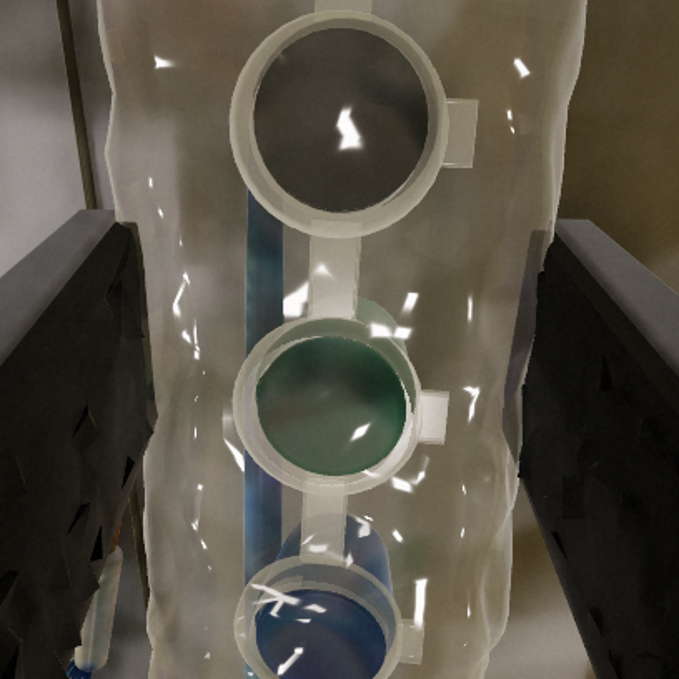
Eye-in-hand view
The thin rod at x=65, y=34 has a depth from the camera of 3.7 inches.
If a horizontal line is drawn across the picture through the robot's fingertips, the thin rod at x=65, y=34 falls above it.
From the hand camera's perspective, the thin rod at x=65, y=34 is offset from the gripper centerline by 1.1 inches up.
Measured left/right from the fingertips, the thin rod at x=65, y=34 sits 1.3 inches left.
